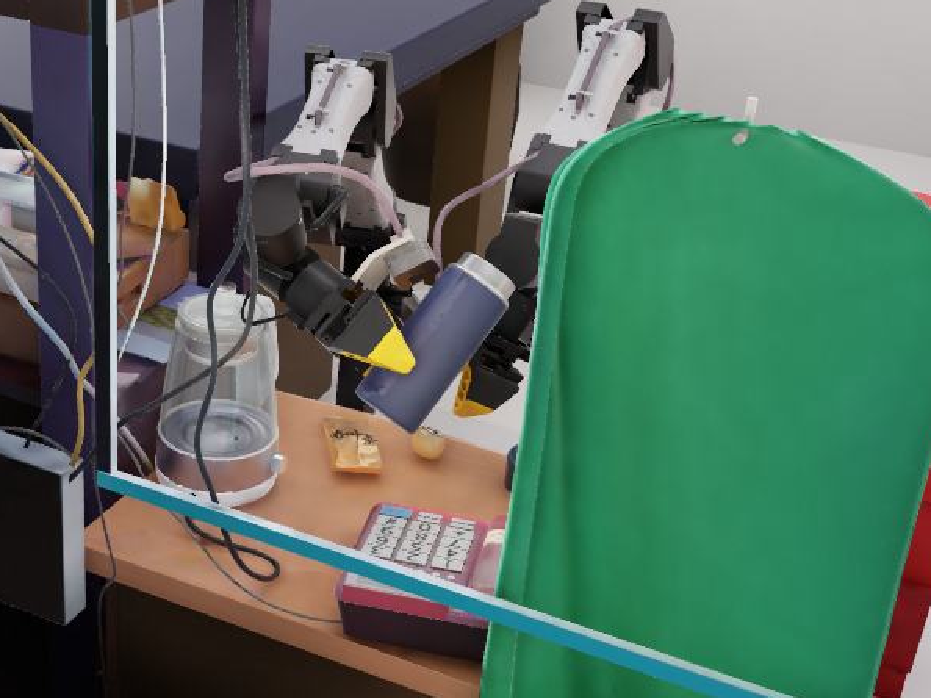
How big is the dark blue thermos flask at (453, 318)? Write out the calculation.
True size ≈ 16.4 cm
Opposite edges: (382, 414), (493, 266)
Size in the image = √((493 − 382)² + (414 − 266)²) = 185 px
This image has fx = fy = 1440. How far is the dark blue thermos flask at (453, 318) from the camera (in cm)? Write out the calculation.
Distance from the camera = focal length × true size / size in the image = 1440 × 16.4 / 185 = 127.7 cm
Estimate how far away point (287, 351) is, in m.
2.39
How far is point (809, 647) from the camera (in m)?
1.07
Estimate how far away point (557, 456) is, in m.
1.14
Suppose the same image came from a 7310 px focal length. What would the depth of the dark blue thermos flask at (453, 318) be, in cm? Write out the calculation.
Distance from the camera = focal length × true size / size in the image = 7310 × 16.4 / 185 = 648.0 cm
